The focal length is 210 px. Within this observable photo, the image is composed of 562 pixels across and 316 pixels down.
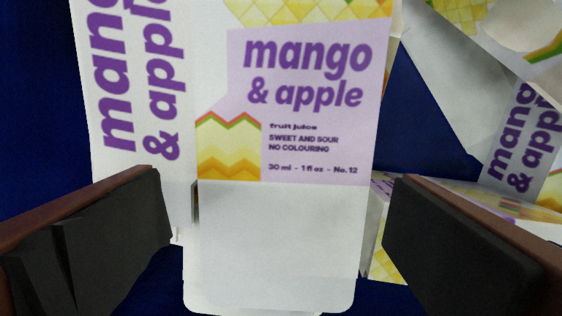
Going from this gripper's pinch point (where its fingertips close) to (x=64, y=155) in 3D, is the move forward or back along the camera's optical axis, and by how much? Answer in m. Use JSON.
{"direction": "forward", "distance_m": 0.040}

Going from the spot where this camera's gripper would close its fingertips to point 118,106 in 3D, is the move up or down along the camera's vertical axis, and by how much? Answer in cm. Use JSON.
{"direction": "up", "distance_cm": 3.5}

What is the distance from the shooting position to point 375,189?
0.356ft

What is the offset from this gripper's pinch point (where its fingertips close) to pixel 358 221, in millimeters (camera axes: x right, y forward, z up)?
(32, 14, -8)

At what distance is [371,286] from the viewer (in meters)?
0.150

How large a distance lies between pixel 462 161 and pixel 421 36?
92mm

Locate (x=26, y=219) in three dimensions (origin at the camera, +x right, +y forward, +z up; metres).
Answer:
(-0.043, 0.035, -0.010)

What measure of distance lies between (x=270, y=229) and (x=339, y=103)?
5.4cm

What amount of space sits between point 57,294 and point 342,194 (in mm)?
75

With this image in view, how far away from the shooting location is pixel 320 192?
0.079 meters

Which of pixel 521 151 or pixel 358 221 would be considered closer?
pixel 358 221

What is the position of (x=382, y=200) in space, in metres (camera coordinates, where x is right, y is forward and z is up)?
(0.047, 0.095, -0.020)

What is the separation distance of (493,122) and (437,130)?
3.5 centimetres

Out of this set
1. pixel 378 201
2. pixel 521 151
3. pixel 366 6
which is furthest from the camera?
pixel 521 151

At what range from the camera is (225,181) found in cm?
7.9

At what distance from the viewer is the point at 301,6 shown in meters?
0.066

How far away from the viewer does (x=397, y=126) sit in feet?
0.488

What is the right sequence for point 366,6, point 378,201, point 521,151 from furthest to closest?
point 521,151
point 378,201
point 366,6

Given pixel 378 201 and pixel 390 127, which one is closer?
pixel 378 201

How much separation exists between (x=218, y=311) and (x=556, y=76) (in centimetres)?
17.9

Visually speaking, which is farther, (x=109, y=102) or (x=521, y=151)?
(x=521, y=151)

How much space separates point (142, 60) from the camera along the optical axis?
7.1cm

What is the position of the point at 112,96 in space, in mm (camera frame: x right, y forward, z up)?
(-61, 74, 22)

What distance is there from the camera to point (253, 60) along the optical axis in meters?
0.070

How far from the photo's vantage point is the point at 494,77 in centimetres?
13.5

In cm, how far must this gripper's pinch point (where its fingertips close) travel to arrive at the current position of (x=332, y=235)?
3.0

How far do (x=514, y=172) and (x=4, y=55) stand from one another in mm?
261
